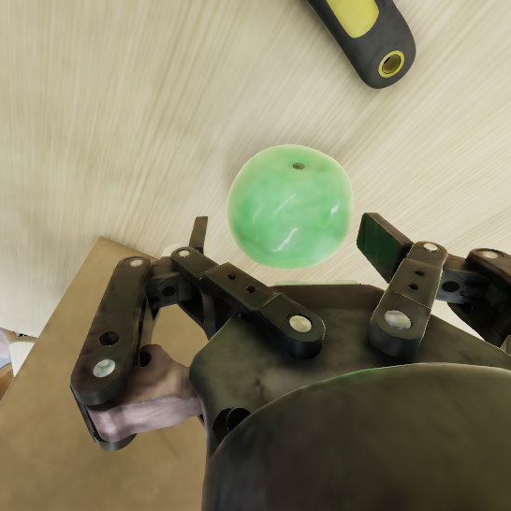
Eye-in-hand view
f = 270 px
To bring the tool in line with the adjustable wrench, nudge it right.
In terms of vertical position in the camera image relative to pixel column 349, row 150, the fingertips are further down.
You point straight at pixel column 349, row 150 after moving 0.05 meters to the right and 0.03 meters up.
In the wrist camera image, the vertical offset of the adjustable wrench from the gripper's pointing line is 0.09 meters up.
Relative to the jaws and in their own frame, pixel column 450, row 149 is 0.12 meters to the right, 0.04 meters up and 0.04 meters forward.
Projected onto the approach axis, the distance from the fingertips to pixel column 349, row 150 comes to 0.04 meters.
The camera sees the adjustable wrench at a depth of 0.13 meters.
